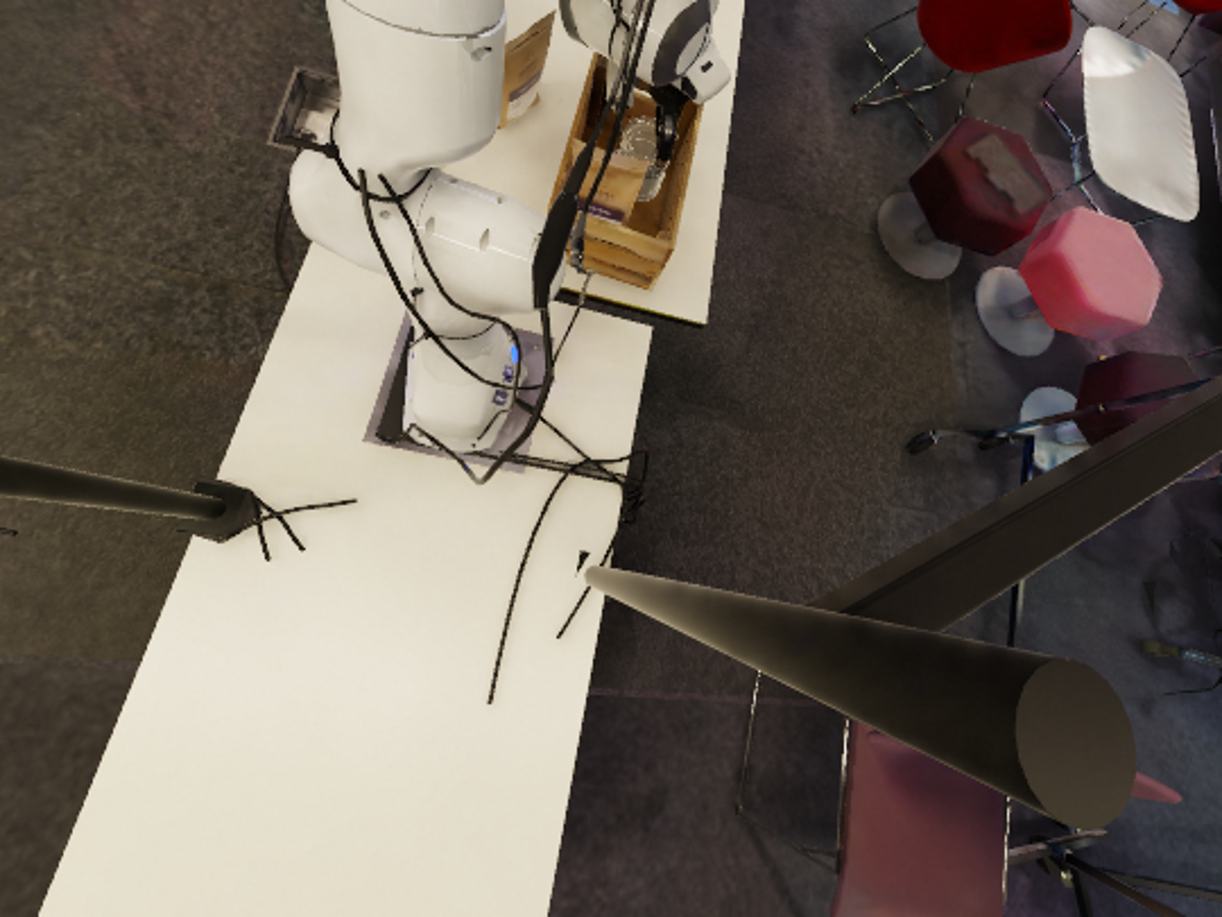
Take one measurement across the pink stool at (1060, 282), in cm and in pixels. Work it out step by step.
Real size ≈ 47.2 cm
Edge pixels: (1034, 238), (1095, 339)
Apparent size = √((1095 - 1034)² + (339 - 238)²) = 118 px
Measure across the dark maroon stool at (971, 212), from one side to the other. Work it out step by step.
Real size ≈ 47.4 cm
Edge pixels: (921, 162), (1008, 249)
Apparent size = √((1008 - 921)² + (249 - 162)²) = 123 px
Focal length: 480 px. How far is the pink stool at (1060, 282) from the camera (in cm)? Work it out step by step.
Distance from the camera = focal length × real size / apparent size = 480 × 47.2 / 118 = 192.0 cm
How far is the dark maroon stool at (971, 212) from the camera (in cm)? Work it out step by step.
Distance from the camera = focal length × real size / apparent size = 480 × 47.4 / 123 = 185.0 cm
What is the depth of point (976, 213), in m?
1.720
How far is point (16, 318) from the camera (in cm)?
130.7
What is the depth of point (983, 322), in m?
2.123
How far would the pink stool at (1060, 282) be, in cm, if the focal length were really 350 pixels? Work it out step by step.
Distance from the camera = focal length × real size / apparent size = 350 × 47.2 / 118 = 140.0 cm
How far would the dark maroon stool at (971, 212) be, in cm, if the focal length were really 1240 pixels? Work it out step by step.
Distance from the camera = focal length × real size / apparent size = 1240 × 47.4 / 123 = 477.9 cm
